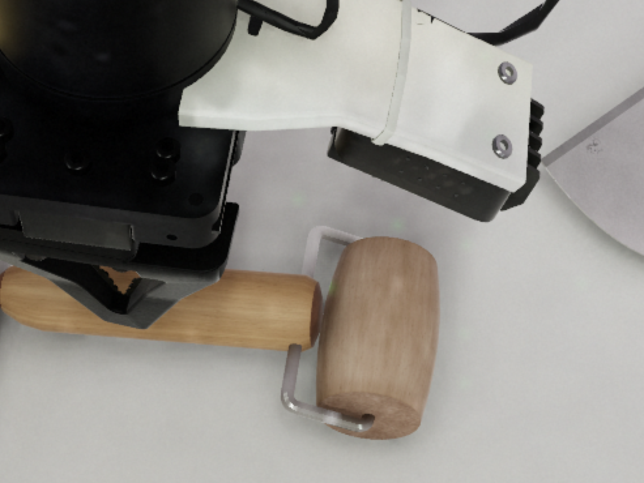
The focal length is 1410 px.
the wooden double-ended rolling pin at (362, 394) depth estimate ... 422 millimeters
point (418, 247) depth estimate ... 451 millimeters
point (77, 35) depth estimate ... 300 millimeters
